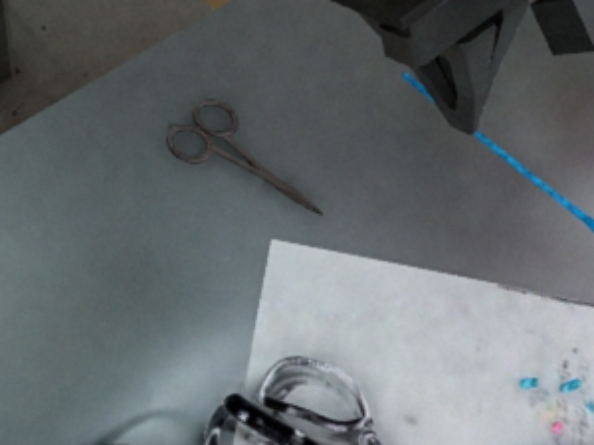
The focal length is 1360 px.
Q1. depth of point <456, 335>
Measure in cm.
A1. 62.7cm

Q2. depth of point <579, 337>
Measure in cm.
A2. 63.2cm

Q3. depth of point <301, 331>
Measure in cm.
A3. 62.1cm

Q4. depth of point <379, 382>
Measure in cm.
A4. 61.2cm

Q5. depth of point <4, 97>
Measure in cm.
A5. 124.6cm

